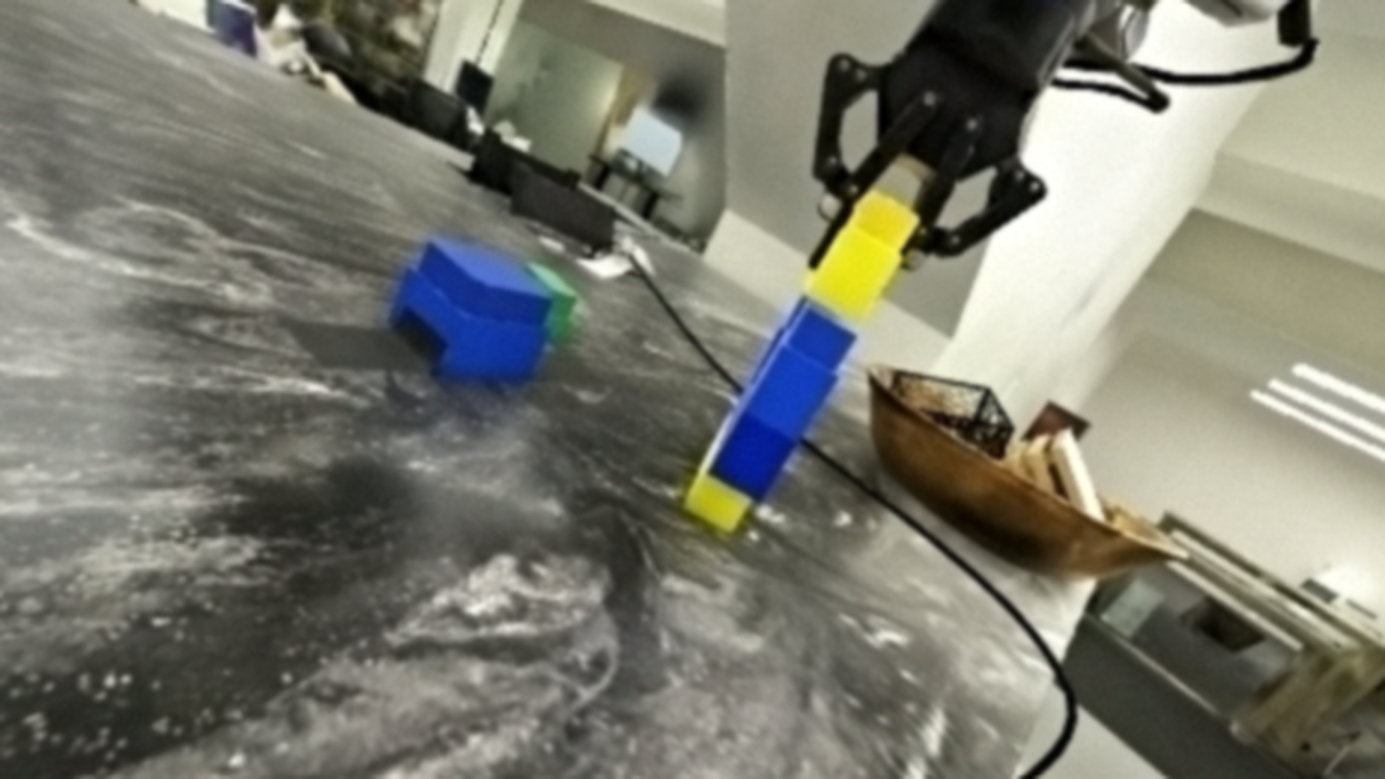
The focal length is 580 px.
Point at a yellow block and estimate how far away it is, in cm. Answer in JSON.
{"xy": [873, 243], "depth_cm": 28.5}
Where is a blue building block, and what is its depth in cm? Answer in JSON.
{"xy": [822, 344], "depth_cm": 27.3}
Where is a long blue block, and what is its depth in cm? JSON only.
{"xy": [741, 470], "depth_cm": 29.3}
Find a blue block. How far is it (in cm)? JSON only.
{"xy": [494, 308], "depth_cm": 32.8}
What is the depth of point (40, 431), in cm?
17.5
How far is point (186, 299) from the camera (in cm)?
27.0
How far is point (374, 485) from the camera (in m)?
0.226
